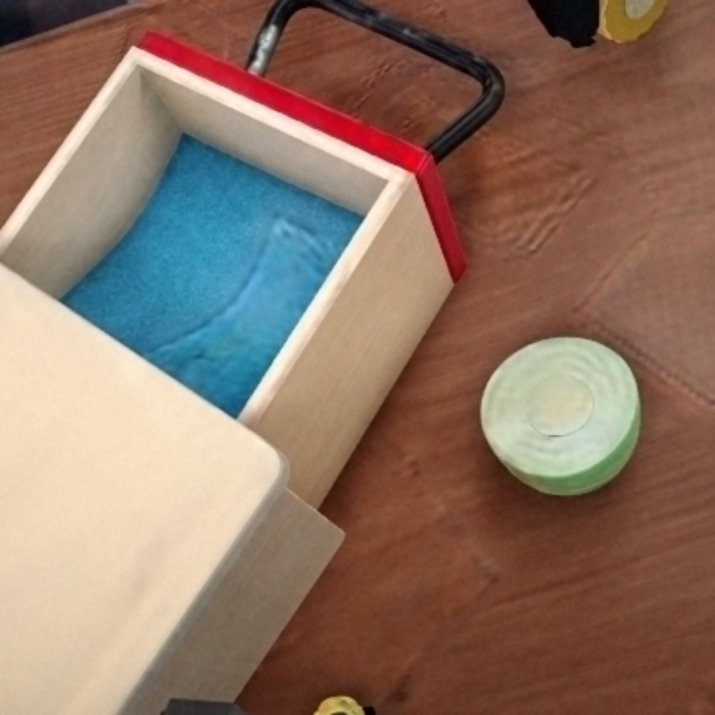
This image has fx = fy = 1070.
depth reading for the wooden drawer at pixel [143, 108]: 0.365m
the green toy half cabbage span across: 0.051m
